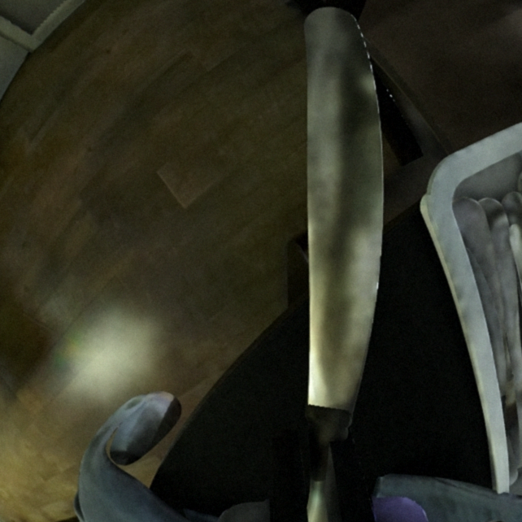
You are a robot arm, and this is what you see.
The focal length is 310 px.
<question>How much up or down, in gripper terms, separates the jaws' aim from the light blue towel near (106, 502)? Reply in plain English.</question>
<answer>I'd say 0.133 m down.</answer>
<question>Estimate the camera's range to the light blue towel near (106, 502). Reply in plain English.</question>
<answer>0.162 m.</answer>
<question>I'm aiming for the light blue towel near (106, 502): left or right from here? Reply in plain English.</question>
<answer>The light blue towel near (106, 502)? left.</answer>
